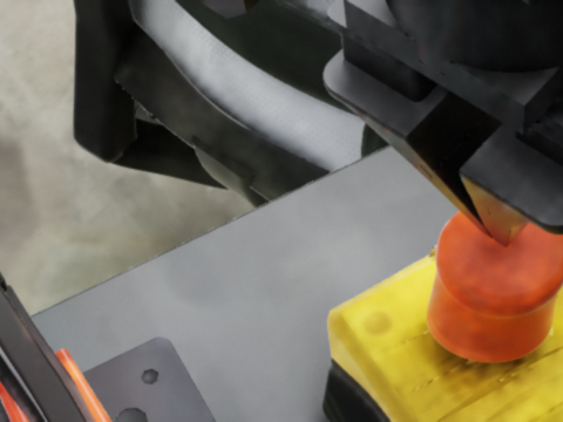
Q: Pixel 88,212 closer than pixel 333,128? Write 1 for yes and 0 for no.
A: 0
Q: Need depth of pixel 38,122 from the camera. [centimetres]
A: About 165.7 centimetres.
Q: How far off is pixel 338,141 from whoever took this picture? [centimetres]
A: It's about 102.1 centimetres away.
